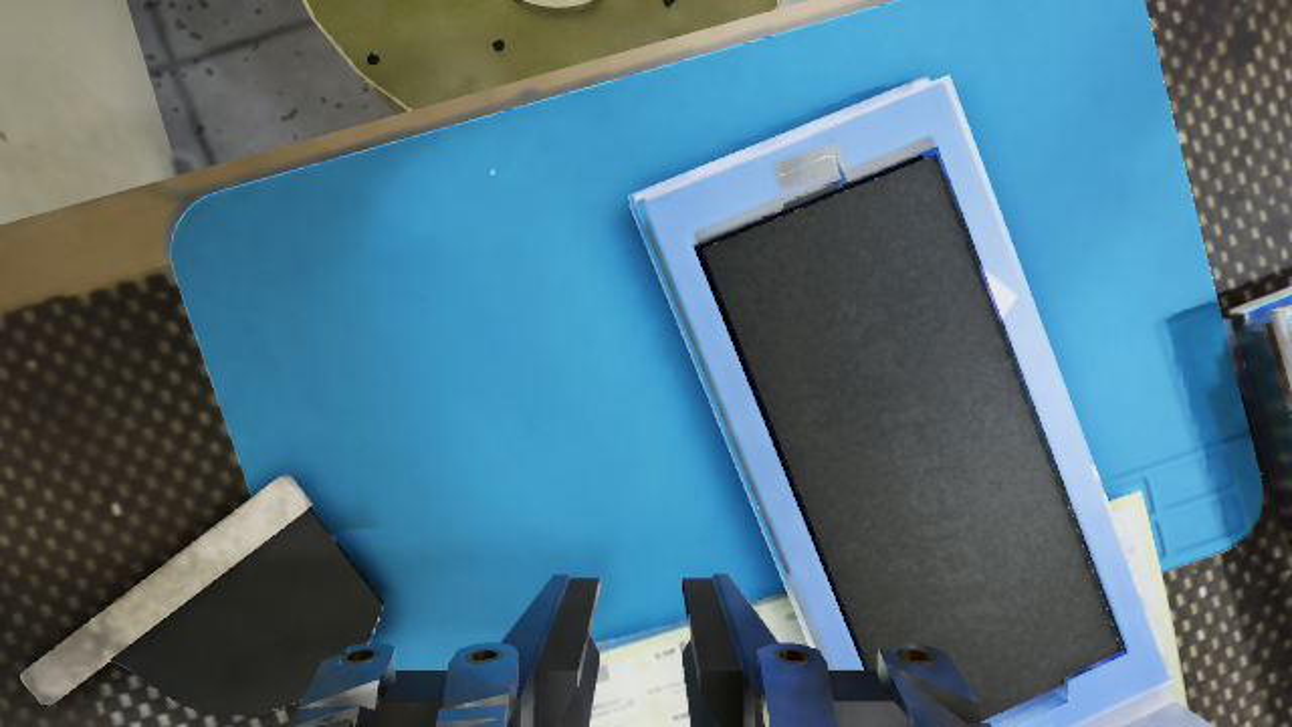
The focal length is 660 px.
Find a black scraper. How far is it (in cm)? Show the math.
Pixel: (267, 590)
Edge pixels: (153, 573), (258, 712)
Size in the image = √((258 − 153)² + (712 − 573)²) = 174 px
Real size ≈ 5.3 cm
Distance = focal length × real size ÷ size in the image = 660 × 5.3 ÷ 174 = 20.1 cm
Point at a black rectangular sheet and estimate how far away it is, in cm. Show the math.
Pixel: (903, 322)
Edge pixels: (818, 202), (1017, 705)
Size in the image = √((1017 − 818)² + (705 − 202)²) = 541 px
Real size ≈ 17.1 cm
Distance = focal length × real size ÷ size in the image = 660 × 17.1 ÷ 541 = 20.9 cm
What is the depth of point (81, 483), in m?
0.204
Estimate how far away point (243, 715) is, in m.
0.211
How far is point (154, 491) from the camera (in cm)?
20.6
